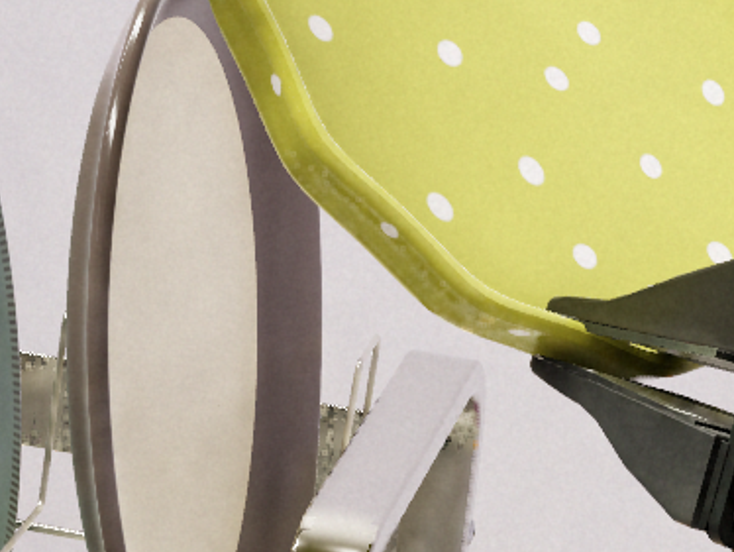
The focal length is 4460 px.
Q: Need depth of the surface at (28, 340) from the camera.
a: 176 cm
b: 83 cm
A: a
Q: how much further is the surface at (256, 403) than the surface at (311, 107) from the cam
a: 27 cm
b: 54 cm
A: a
Q: What's the range from the camera to the surface at (197, 215)?
a: 122 cm
b: 35 cm
c: 65 cm
A: a
Q: Find the depth of the surface at (473, 393).
a: 27 cm
b: 44 cm
c: 74 cm
d: 124 cm
A: d
Q: Let me check the distance from the surface at (28, 340) to the surface at (197, 215).
a: 55 cm
b: 16 cm
c: 30 cm
d: 9 cm
A: a
Q: which one is more distant the surface at (611, 134) or the surface at (240, 175)
a: the surface at (611, 134)
b: the surface at (240, 175)
A: b
